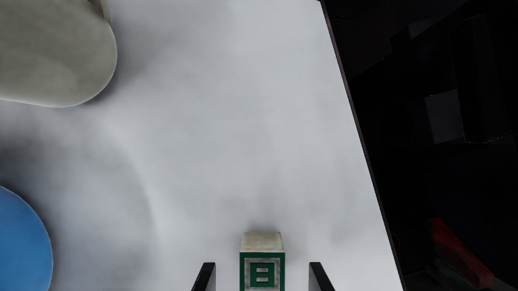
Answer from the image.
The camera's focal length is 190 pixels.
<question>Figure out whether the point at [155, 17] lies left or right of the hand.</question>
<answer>left</answer>
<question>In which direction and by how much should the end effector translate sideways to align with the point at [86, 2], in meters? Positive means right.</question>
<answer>-0.111</answer>
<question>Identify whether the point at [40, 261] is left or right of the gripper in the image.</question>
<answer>left</answer>
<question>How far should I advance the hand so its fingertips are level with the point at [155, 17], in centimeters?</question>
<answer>3.0</answer>
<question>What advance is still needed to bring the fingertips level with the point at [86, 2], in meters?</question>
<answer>0.009</answer>
